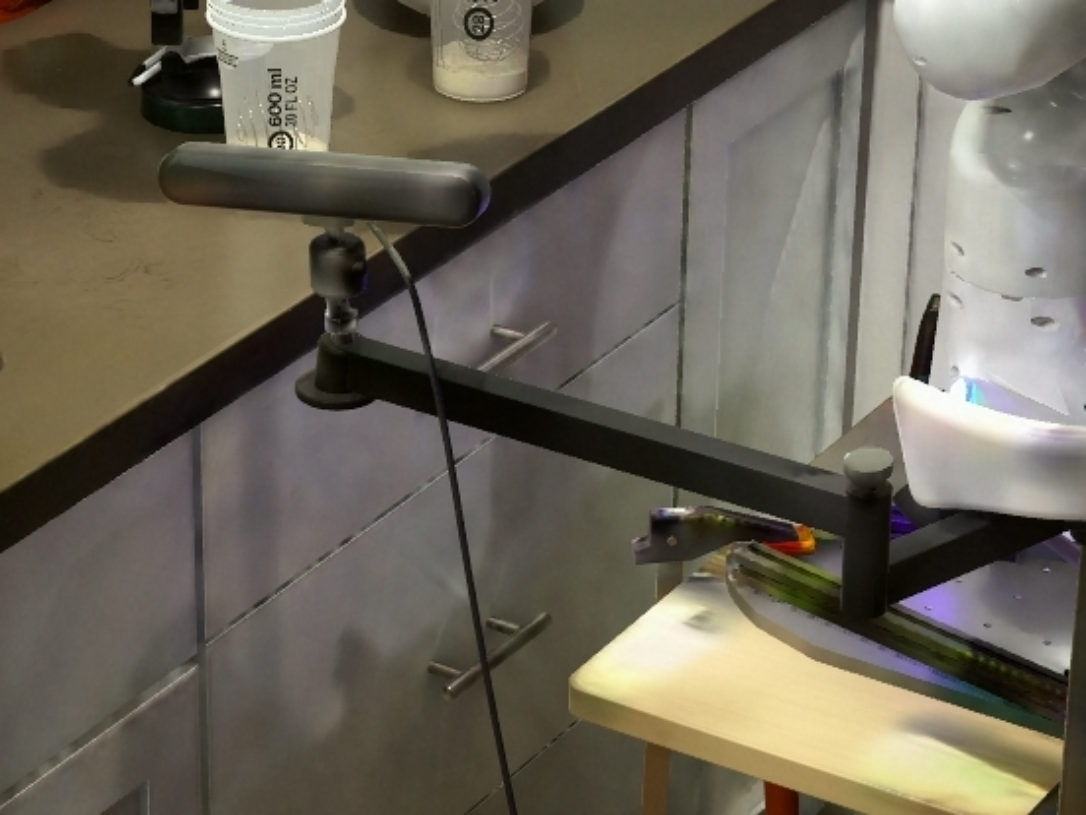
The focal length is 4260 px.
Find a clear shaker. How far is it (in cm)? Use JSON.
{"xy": [479, 4], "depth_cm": 294.1}
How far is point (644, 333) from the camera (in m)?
3.134
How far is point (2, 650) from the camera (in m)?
2.523
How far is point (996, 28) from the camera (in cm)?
246.1
